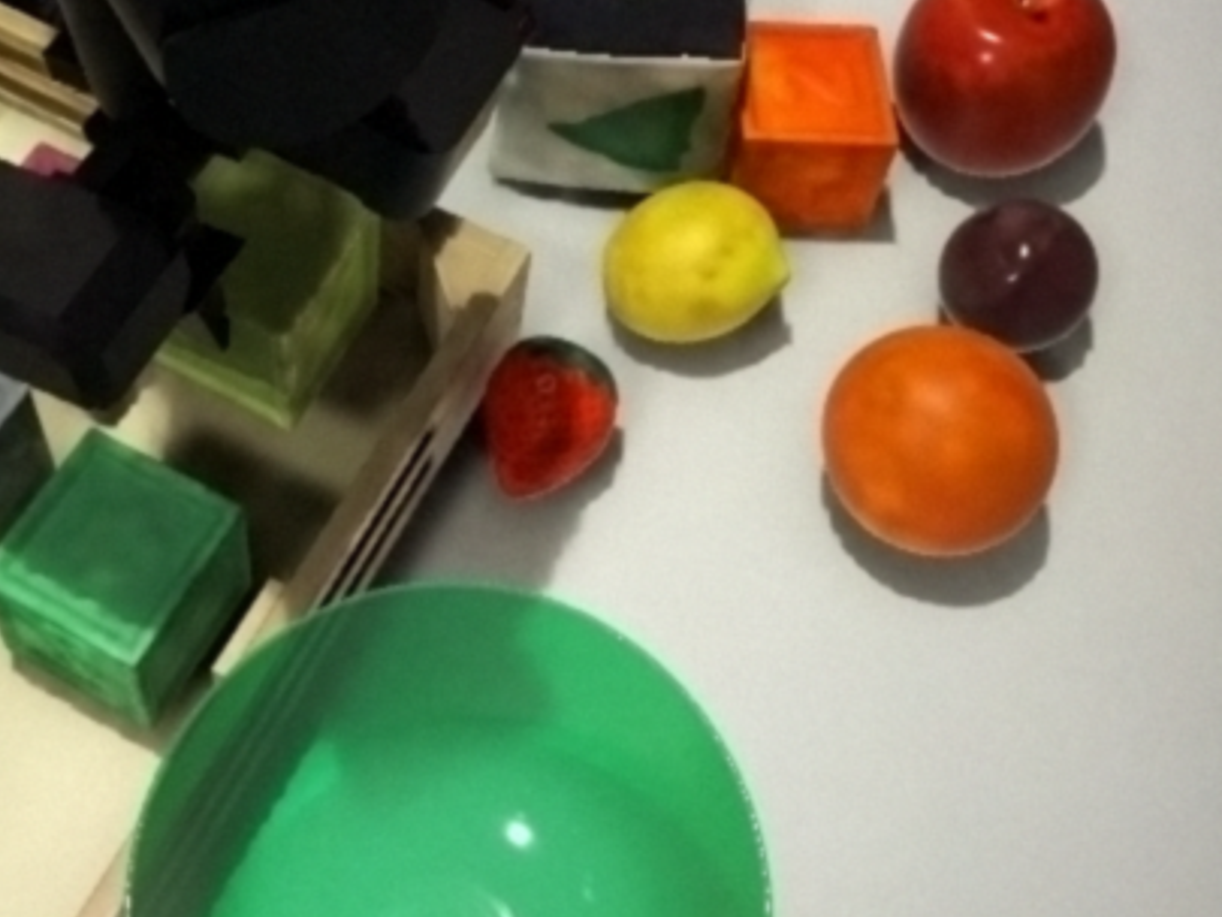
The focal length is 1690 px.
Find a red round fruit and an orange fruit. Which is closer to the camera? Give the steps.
Red round fruit: at (1012, 58), depth: about 57.7 cm
Orange fruit: at (964, 475), depth: about 49.4 cm
Comparison: 49.4 < 57.7
Closer: orange fruit
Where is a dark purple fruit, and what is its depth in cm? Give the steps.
Pixel: (1027, 257)
Edges: (947, 239), (1091, 304)
Span in pixels = sqrt((1091 - 947)^2 + (304 - 239)^2) = 158 px
True span: about 5.0 cm
Distance from the camera = focal length * true span / span in pixels = 1690 * 5.0 / 158 = 53.5 cm
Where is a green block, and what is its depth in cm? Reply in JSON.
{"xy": [76, 598], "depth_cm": 46.7}
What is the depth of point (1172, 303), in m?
0.604
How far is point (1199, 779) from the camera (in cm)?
50.6
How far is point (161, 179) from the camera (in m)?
0.413
